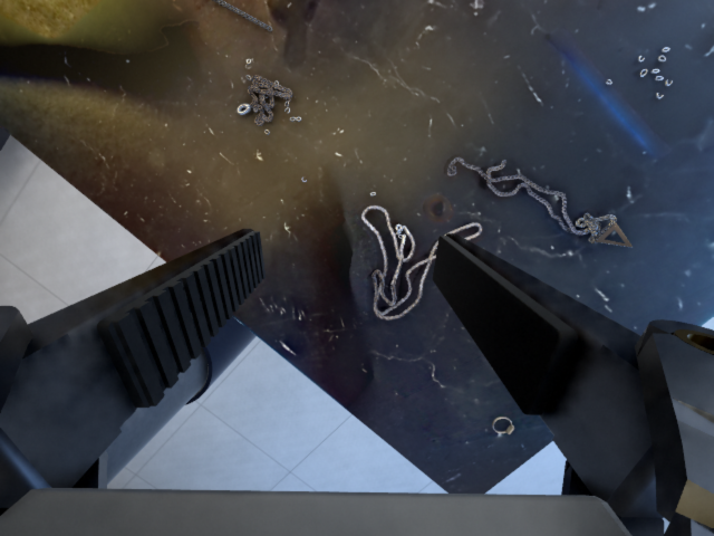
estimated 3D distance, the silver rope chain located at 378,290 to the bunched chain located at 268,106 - 16.6 centimetres.
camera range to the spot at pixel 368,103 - 18.1 centimetres.
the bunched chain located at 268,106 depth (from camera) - 17.8 centimetres.
